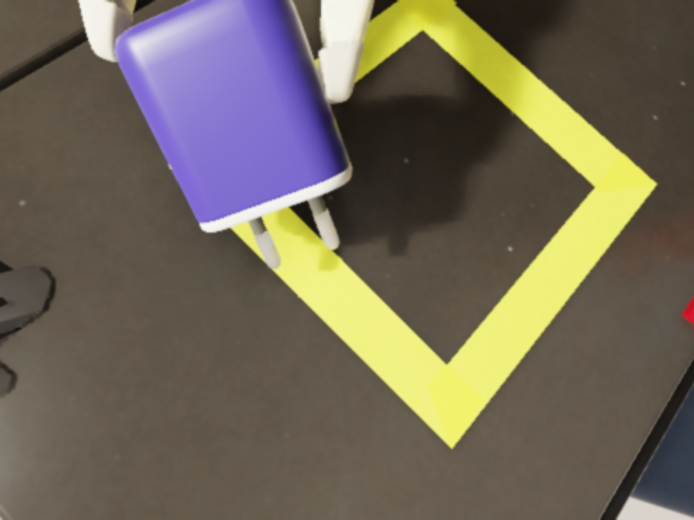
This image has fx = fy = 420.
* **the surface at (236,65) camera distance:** 9.3 centimeters
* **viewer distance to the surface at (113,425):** 12.1 centimeters
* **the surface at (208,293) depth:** 13.5 centimeters
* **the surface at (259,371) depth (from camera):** 13.1 centimeters
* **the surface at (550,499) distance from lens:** 13.2 centimeters
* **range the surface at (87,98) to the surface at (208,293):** 8.4 centimeters
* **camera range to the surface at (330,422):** 12.9 centimeters
